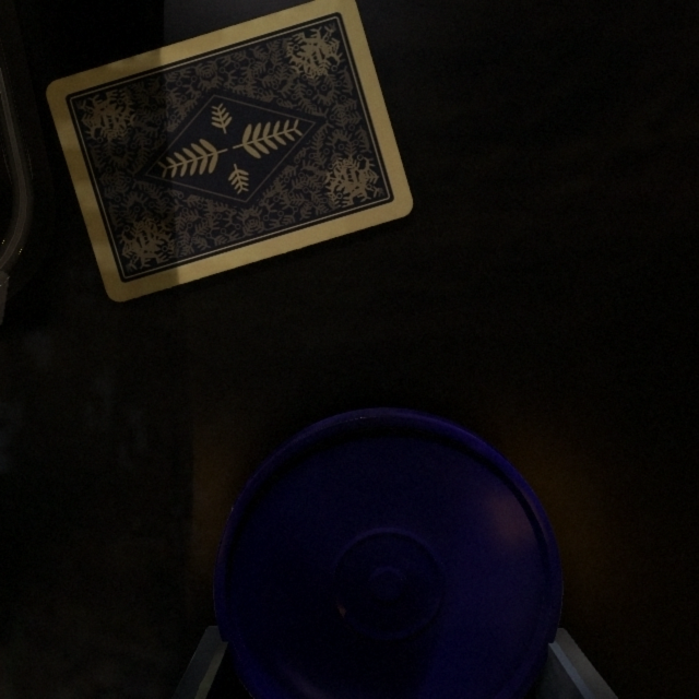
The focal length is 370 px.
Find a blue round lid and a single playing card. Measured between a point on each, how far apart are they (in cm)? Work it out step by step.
Blue round lid: pixel (464, 564), depth ≈ 9.6 cm
Single playing card: pixel (208, 172), depth ≈ 10.3 cm
Gap in the image plane ≈ 12.5 cm
Depth gap = 10.3 - 9.6 = 0.7 cm
Straight-line distance = √(gap in the image plane² + depth gap²) = √(12.5² + 0.7²) = 12.5 cm
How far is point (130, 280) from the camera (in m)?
0.104
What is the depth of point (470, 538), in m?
0.096
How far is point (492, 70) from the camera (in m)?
0.104
